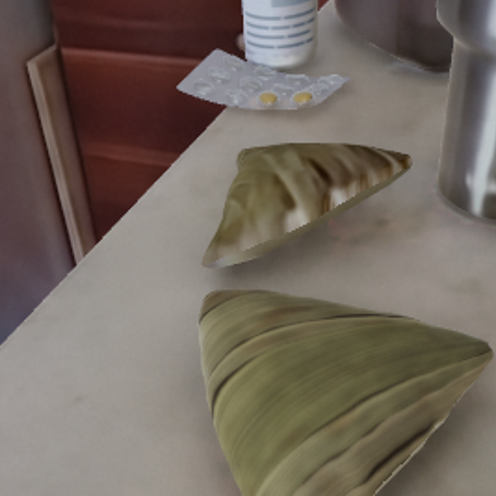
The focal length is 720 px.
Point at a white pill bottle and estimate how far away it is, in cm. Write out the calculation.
Position in the image: (292, 2)
Endpoints: (243, 10), (317, 6)
Apparent size = √((317 − 243)² + (10 − 6)²) = 74 px
Real size ≈ 5.3 cm
Distance = focal length × real size / apparent size = 720 × 5.3 / 74 = 51.6 cm
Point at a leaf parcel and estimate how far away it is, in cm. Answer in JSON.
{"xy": [296, 197], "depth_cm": 32.9}
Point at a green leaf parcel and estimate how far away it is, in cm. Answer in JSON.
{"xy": [342, 430], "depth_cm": 22.2}
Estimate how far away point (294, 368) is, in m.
0.235
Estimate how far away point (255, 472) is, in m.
0.223
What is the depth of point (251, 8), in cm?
51.5
